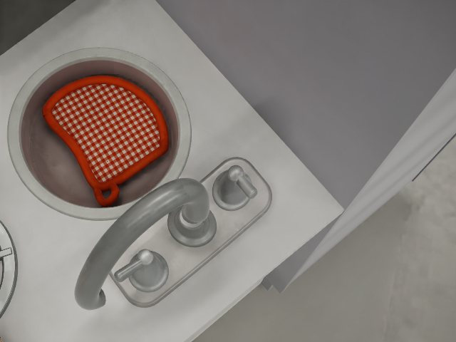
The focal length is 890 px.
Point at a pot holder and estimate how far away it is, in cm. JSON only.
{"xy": [87, 118], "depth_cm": 82.1}
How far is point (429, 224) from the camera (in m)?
1.267
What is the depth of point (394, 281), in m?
1.236
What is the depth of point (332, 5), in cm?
57.8
